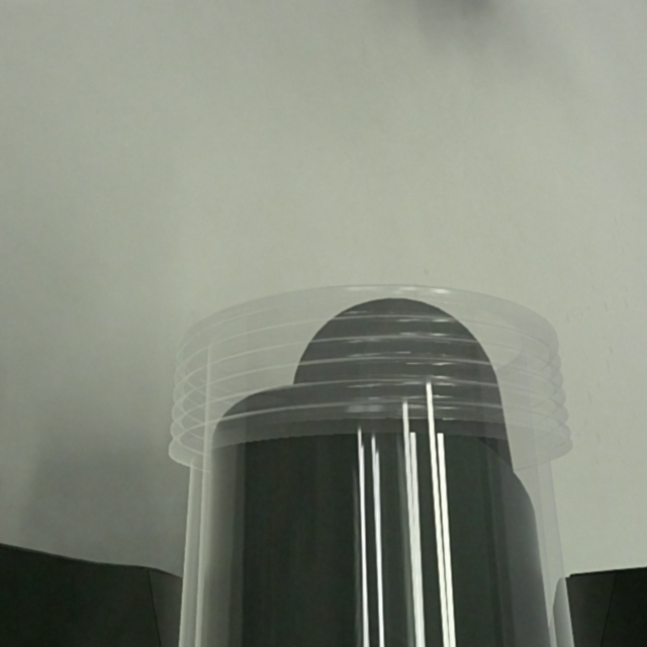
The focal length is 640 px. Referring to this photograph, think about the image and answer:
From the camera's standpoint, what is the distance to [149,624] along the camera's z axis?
7.5cm

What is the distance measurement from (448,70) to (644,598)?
278 mm

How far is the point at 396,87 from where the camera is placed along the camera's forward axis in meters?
0.266

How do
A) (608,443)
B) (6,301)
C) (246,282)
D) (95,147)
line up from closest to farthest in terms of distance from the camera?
1. (6,301)
2. (95,147)
3. (246,282)
4. (608,443)

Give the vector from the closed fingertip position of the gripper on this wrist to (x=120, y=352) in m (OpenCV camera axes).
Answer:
(-0.054, -0.028, 0.059)

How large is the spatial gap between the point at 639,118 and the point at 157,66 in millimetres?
436

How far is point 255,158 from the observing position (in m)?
0.198

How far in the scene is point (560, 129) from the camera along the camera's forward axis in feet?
1.237

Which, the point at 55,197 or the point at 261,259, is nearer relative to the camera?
the point at 55,197

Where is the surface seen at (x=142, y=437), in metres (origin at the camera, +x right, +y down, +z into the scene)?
(-0.042, 0.026, 0.148)

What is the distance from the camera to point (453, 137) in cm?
28.7

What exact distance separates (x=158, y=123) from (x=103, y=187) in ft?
0.094

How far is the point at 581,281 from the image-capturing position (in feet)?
1.105

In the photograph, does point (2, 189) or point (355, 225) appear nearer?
point (2, 189)

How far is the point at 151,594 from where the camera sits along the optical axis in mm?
76

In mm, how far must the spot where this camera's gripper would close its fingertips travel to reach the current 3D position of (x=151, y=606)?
31

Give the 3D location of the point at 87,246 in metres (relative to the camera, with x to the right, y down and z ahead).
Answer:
(-0.056, -0.018, 0.152)

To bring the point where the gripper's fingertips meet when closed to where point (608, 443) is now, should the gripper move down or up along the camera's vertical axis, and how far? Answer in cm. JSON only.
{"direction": "down", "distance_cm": 2.3}

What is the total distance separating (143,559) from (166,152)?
0.344 ft

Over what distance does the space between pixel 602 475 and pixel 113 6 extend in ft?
0.880

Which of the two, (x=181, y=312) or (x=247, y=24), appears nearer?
(x=181, y=312)

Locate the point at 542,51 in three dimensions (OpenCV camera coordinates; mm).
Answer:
(135, -168, 394)

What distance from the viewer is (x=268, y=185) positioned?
199 mm

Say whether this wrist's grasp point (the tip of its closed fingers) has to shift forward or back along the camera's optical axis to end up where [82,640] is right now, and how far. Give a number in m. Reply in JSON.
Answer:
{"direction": "back", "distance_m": 0.034}

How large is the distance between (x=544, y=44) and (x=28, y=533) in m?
0.399

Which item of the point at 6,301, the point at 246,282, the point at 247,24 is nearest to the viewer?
the point at 6,301

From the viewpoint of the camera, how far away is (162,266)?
164mm
